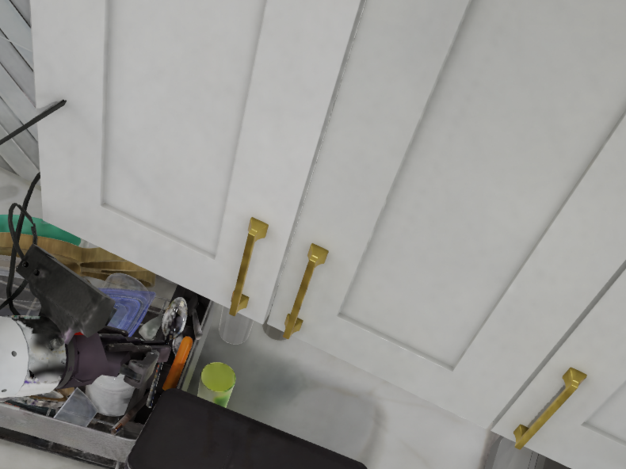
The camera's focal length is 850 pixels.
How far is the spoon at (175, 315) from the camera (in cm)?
113.3
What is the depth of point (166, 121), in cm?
84.8
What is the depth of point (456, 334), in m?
0.94
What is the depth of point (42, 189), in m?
0.99
